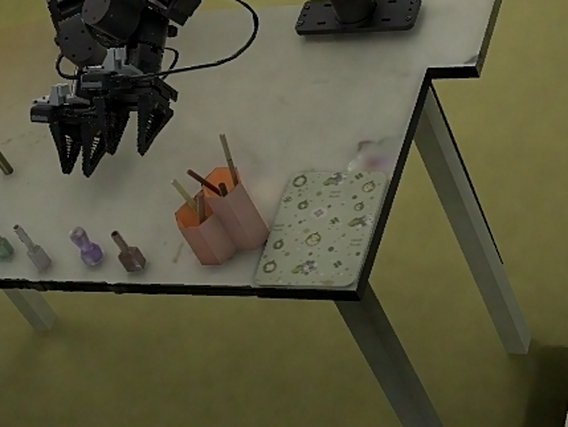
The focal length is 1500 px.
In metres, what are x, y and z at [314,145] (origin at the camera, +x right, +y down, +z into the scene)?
(0.045, -0.101, 2.222)

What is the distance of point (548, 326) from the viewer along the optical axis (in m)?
2.78

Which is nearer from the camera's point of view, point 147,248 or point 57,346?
point 147,248

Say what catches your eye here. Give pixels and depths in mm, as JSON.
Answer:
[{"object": "green patterned slab", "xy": [336, 238], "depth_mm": 2078}]

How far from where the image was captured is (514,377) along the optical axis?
2738 mm

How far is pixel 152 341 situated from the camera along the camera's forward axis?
3112mm

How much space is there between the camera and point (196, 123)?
2.35 metres

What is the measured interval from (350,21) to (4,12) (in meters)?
1.96

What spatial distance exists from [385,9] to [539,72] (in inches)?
38.10

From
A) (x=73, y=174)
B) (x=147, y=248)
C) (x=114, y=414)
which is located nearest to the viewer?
(x=147, y=248)

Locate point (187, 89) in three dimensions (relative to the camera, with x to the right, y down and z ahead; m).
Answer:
(-0.155, -0.198, 2.408)

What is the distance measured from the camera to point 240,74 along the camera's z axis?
2.38 m

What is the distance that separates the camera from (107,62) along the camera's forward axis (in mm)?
2032

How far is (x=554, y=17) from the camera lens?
3.30m

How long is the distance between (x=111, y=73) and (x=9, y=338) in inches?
53.23

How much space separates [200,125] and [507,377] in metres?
0.80

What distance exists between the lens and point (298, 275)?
2059mm

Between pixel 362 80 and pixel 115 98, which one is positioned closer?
pixel 115 98
